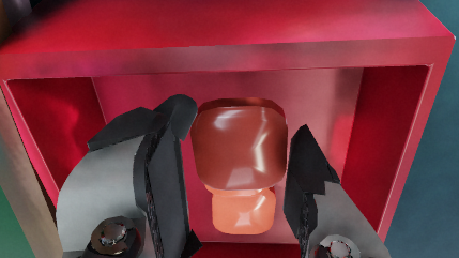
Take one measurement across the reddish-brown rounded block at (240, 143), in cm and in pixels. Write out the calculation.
Physical size ≈ 3.3 cm
Edges: (191, 143), (287, 143)
Apparent size = 287 - 191 = 96 px
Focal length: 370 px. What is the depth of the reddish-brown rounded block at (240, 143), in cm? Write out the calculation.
Depth = focal length · physical size / apparent size = 370 · 3.3 / 96 = 12.7 cm
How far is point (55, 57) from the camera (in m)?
0.096
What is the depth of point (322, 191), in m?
0.104
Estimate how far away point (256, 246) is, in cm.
22.1
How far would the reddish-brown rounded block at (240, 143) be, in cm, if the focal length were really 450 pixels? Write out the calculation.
Depth = focal length · physical size / apparent size = 450 · 3.3 / 96 = 15.5 cm
